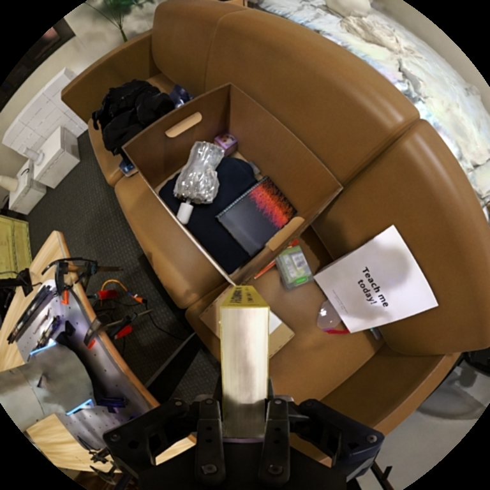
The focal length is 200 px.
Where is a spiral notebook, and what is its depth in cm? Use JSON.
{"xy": [248, 226], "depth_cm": 57.4}
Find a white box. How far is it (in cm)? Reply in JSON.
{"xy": [53, 168], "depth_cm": 100.4}
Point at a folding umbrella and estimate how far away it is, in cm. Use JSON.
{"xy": [196, 178], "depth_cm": 50.9}
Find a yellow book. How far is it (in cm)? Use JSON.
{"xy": [242, 390], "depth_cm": 10.6}
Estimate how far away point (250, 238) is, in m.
0.57
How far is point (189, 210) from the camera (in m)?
0.53
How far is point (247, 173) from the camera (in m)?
0.60
